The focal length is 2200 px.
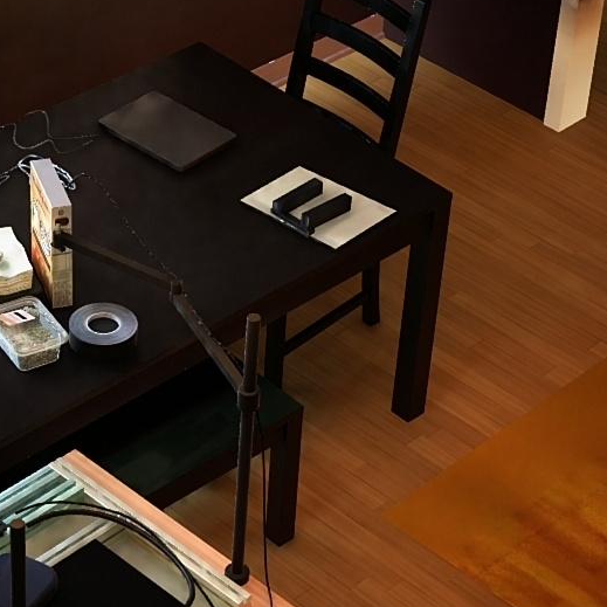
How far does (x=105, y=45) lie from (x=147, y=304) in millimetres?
1714

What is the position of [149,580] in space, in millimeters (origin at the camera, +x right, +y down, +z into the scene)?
(-299, 537, 4269)

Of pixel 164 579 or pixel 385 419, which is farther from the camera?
pixel 385 419

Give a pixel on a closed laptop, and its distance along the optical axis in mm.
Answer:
[193,140], 5652 mm

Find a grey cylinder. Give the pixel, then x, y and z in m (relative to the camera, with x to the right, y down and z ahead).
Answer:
(123,349), at (-0.405, 0.103, 4.957)

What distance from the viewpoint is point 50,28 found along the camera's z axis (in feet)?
21.11

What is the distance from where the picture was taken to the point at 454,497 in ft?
18.89

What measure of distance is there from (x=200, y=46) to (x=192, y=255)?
96.7cm

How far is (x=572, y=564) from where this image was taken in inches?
219.80

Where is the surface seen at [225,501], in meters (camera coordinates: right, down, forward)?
(-0.203, 0.511, 5.696)

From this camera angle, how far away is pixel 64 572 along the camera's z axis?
4.27 m

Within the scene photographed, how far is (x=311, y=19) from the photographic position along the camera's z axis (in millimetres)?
6036

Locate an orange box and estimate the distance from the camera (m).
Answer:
(53,211), 4.929 m

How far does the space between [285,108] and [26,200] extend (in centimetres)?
80.2

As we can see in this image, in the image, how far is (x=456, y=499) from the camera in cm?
575.0

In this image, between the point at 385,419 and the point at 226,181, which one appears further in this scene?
the point at 385,419

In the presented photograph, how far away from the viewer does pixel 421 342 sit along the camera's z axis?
5.82 metres

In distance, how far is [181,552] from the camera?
175.97 inches

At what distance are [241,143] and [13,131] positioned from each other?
1.924ft

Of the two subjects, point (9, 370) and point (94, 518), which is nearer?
point (94, 518)
